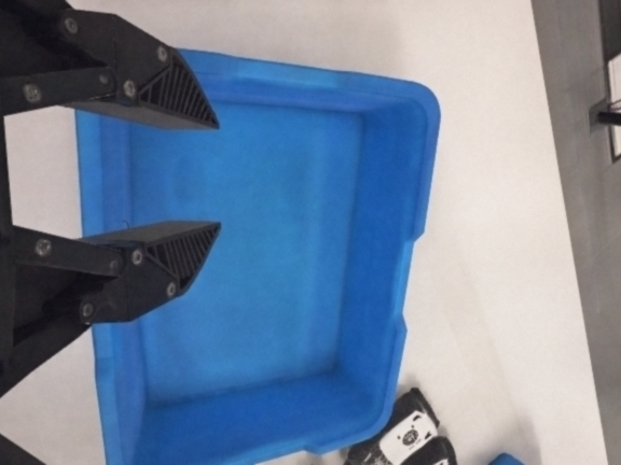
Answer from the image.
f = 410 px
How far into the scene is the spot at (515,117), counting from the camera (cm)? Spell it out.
Forty-three centimetres.
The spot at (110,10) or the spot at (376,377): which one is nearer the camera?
The spot at (110,10).
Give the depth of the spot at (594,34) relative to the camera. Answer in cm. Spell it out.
One hundred forty-one centimetres.
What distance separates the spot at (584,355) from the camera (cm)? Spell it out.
Sixty-four centimetres.
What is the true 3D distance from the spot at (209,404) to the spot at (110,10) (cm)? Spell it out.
Thirty-two centimetres.
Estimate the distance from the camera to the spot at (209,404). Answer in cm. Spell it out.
Thirty-nine centimetres.
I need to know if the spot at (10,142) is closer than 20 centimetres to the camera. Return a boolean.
False
